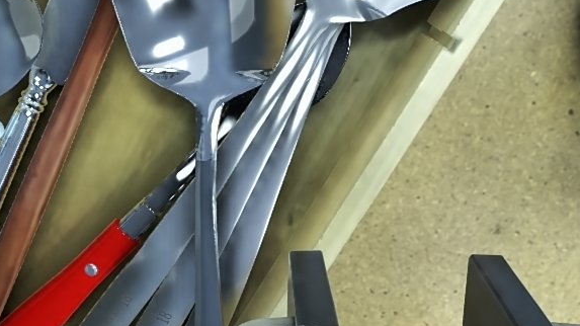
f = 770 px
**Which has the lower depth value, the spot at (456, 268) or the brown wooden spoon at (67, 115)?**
the brown wooden spoon at (67, 115)

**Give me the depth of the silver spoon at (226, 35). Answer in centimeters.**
~24.8 cm

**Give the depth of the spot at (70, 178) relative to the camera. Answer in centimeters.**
~27.6 cm

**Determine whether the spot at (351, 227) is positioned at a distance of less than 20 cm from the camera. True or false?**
false

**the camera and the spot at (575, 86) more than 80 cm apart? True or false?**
false

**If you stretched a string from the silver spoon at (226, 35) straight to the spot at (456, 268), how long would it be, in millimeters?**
~230 mm

